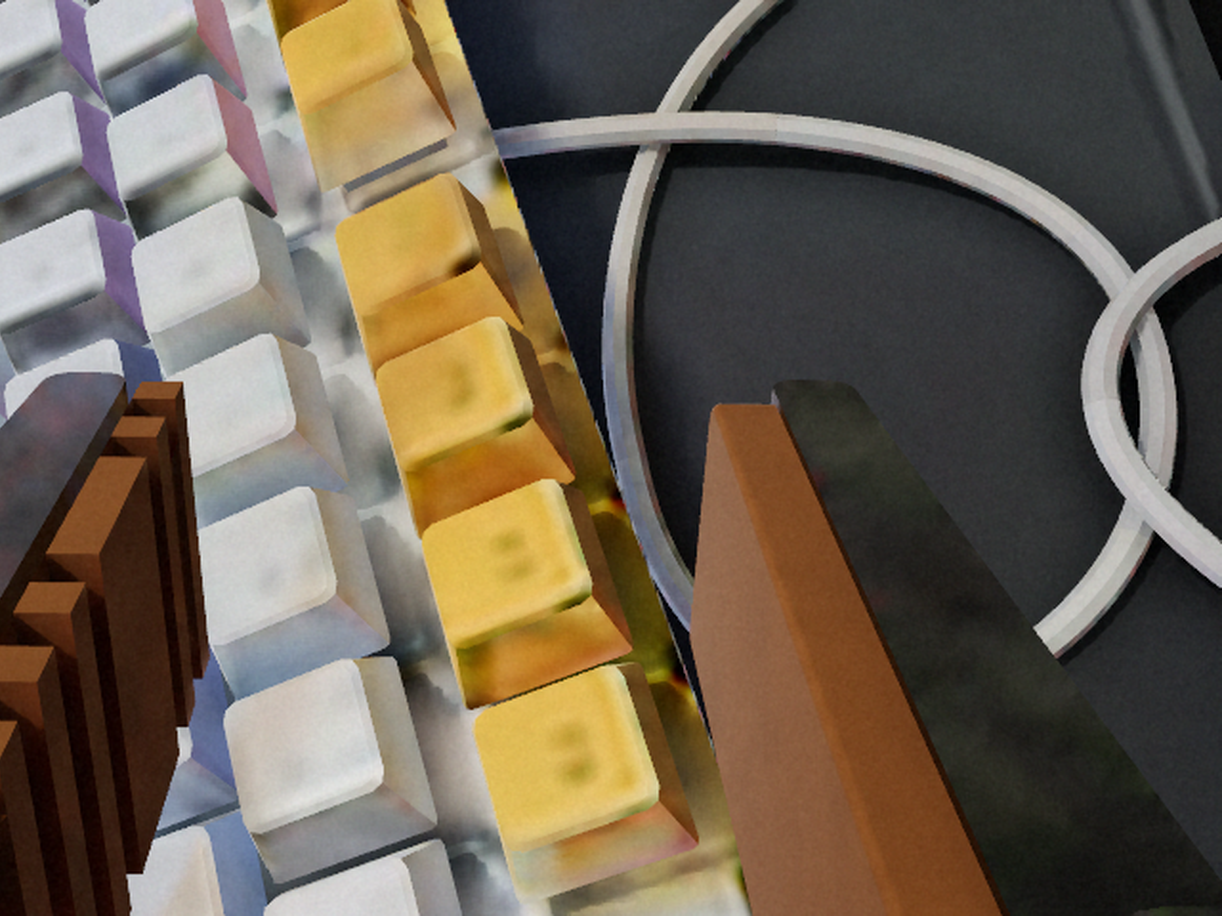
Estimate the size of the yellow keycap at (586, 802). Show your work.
Real size ≈ 1.8 cm
Endpoints: (548, 685), (610, 875)
Size in pixels = √((610 - 548)² + (875 - 685)²) = 200 px
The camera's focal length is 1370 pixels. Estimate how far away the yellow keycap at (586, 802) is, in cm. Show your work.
Depth = focal length × real size / size in pixels = 1370 × 1.8 / 200 = 12.3 cm
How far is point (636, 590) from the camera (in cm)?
13.3
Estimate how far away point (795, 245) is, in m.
0.168
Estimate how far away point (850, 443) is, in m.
0.062
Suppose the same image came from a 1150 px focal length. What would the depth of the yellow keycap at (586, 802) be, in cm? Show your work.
Depth = focal length × real size / size in pixels = 1150 × 1.8 / 200 = 10.3 cm
